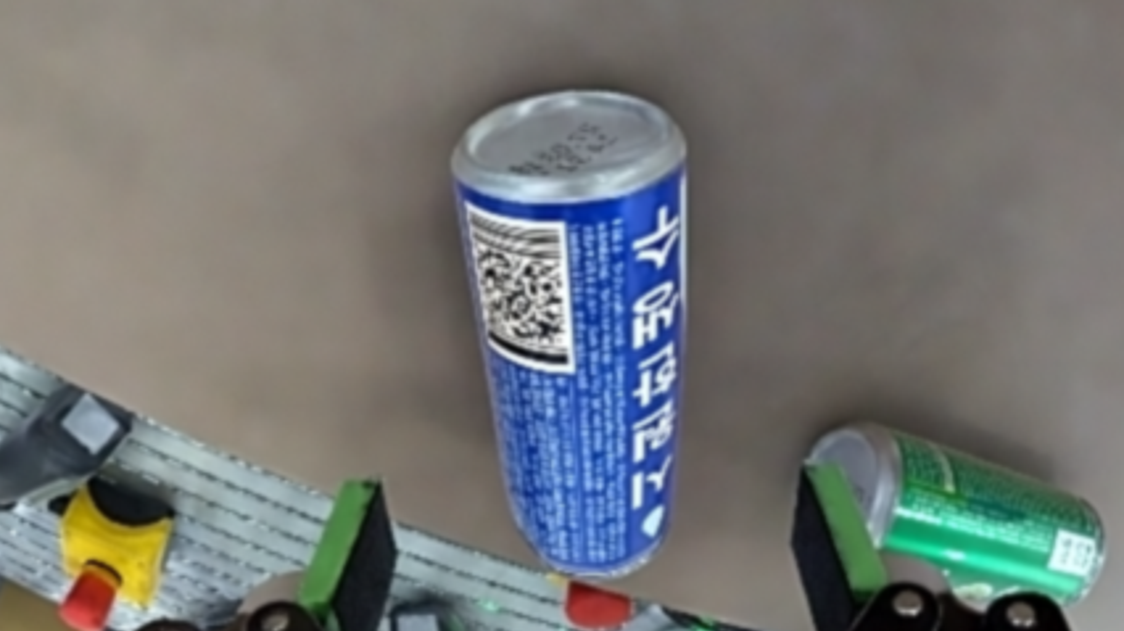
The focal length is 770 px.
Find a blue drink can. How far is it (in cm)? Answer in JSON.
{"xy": [573, 283], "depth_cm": 15.8}
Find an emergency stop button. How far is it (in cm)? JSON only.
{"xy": [93, 531], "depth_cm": 43.4}
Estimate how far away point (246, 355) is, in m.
0.24
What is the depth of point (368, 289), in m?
0.23
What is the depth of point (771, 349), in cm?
23.6
